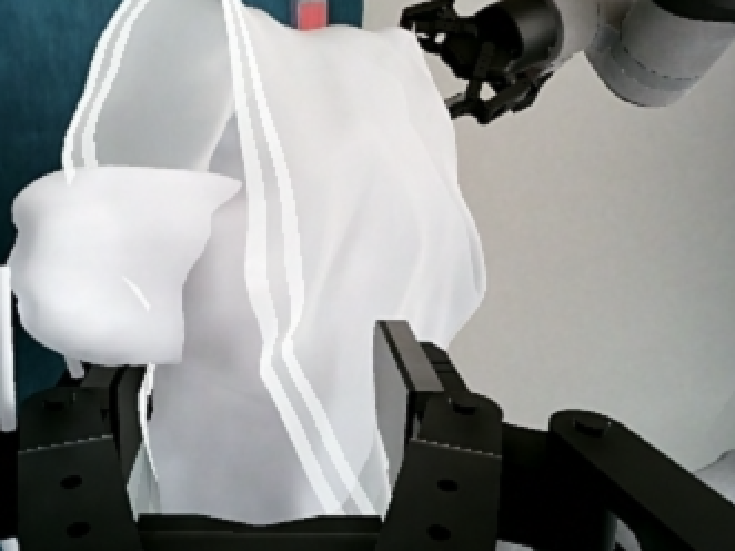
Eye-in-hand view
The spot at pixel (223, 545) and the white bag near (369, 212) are 104 mm apart.
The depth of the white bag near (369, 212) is 171 mm.
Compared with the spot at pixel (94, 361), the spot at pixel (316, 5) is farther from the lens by 595 mm.
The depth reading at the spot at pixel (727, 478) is 654 mm.
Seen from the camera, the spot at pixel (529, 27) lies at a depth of 665 mm.
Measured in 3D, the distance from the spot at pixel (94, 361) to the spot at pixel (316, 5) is 670 mm.
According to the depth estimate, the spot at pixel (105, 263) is 113 mm from the camera.
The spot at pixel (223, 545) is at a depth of 80 mm.
